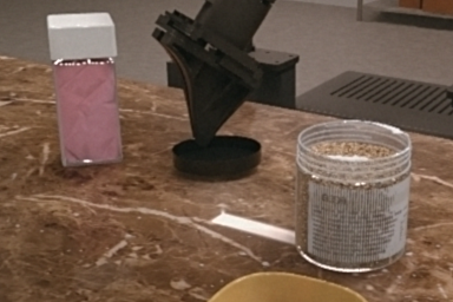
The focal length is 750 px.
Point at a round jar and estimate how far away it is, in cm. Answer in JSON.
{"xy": [337, 165], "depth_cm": 51.8}
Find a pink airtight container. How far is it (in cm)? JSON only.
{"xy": [80, 122], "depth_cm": 70.6}
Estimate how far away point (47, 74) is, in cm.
101.7
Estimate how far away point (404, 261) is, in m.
0.563
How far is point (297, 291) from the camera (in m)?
0.464
